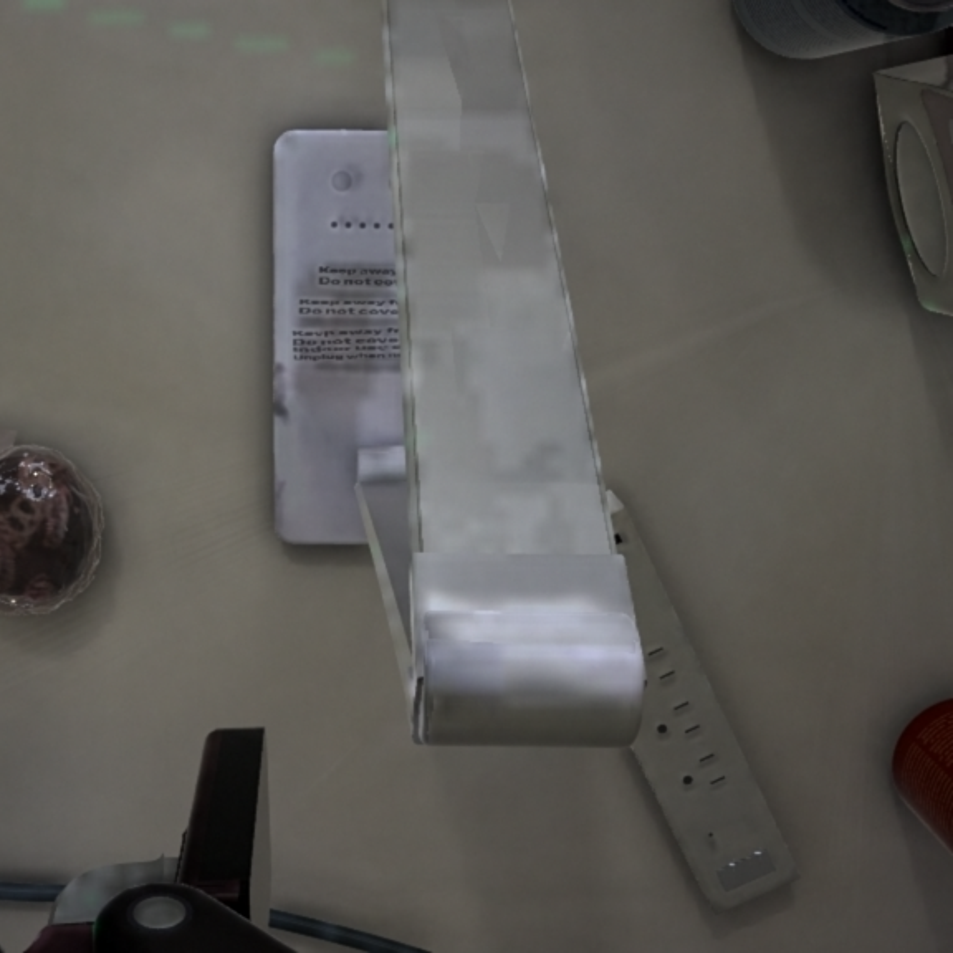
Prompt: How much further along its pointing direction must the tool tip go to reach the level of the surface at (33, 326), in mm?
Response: 413

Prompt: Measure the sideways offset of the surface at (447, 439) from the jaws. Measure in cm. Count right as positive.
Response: -1.3

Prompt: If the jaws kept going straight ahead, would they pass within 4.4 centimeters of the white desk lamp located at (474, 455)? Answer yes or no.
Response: Yes.

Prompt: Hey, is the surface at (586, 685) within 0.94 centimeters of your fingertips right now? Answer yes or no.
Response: No.

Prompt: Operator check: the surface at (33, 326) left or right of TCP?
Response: left

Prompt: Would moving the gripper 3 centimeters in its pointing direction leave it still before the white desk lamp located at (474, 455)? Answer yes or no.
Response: Yes.

